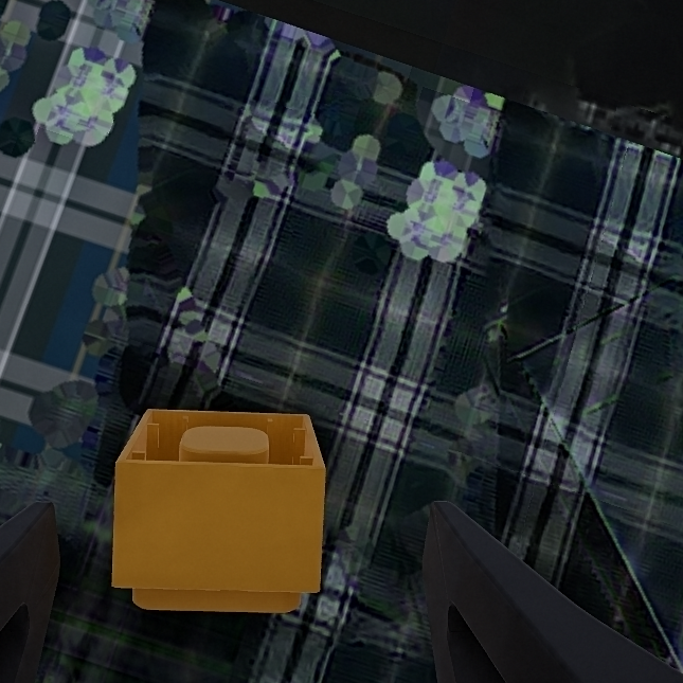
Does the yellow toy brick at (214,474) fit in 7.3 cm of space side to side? Yes.
